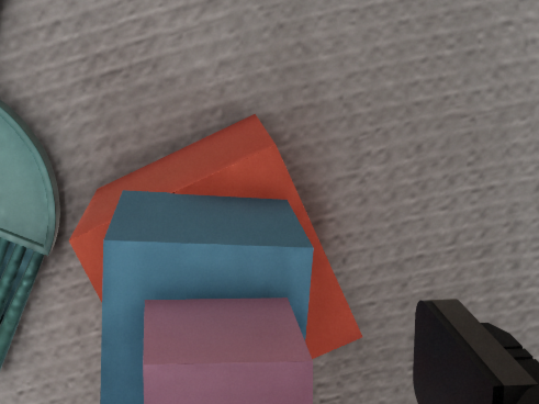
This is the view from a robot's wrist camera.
Is the spot at [154, 70] right of the gripper or left of it?
(a) left
(b) right
a
The blue cube at [160, 265]: how far above or below the gripper axis, as the wrist camera sees it? Report lengths in cm.
0.7 centimeters up.
Work out how far left or right the blue cube at [160, 265] is from the claw. Report lengths in cm.
0.8 centimeters to the left.
In the approach direction, what's the distance between the fingertips and the blue cube at [160, 265]?
(a) 6.0 centimeters
(b) 2.8 centimeters
b
Would lining up on the spot at [400, 187] mean heading right?
(a) Yes
(b) No
a
How far above or below the gripper's pointing line is the spot at [154, 70] in the wrist camera image?
(a) 4.3 centimeters down
(b) 4.3 centimeters up
b
